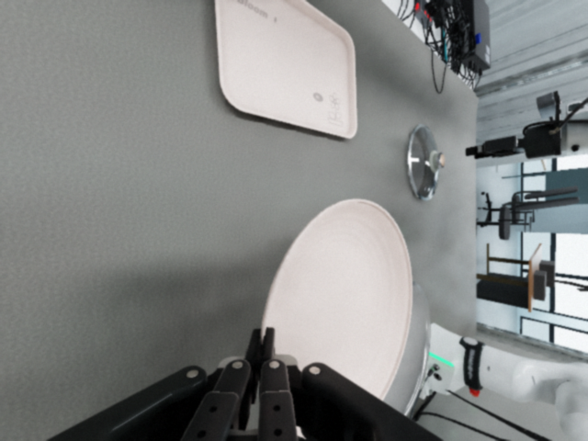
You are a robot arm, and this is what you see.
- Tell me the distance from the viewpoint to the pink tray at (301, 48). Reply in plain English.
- 0.416 m, roughly.
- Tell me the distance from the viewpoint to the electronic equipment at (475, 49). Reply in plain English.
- 0.959 m, roughly.
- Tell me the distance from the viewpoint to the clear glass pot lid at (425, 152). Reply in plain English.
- 0.707 m, roughly.
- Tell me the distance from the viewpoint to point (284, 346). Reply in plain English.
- 0.180 m, roughly.
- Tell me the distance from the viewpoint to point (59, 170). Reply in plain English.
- 0.224 m, roughly.
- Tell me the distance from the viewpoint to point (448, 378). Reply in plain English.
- 0.692 m, roughly.
